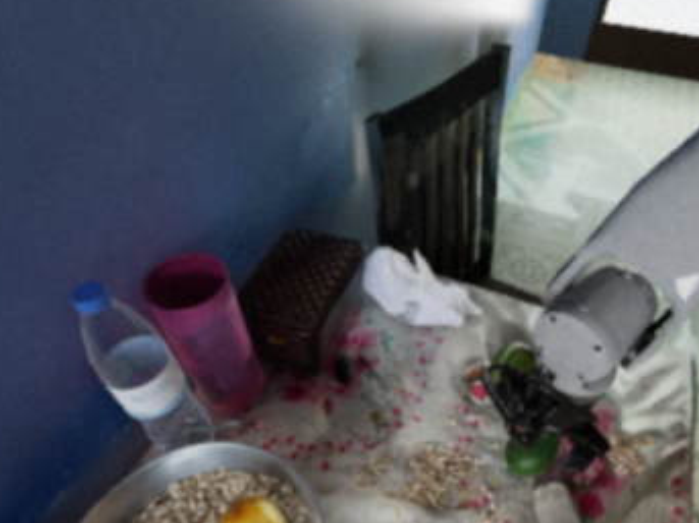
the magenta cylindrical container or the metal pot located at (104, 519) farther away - the magenta cylindrical container
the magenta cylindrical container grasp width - 9.6 cm
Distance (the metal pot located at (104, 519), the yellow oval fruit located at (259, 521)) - 18.6 cm
